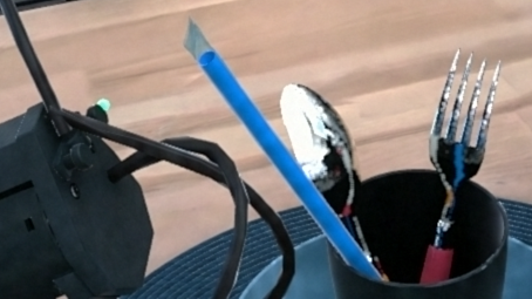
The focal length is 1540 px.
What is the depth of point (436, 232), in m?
0.679
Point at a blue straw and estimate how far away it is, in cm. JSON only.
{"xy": [339, 235], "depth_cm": 61.5}
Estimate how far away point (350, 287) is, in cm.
63.3
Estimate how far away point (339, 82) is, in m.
0.978
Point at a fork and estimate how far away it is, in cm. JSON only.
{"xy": [437, 260], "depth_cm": 67.9}
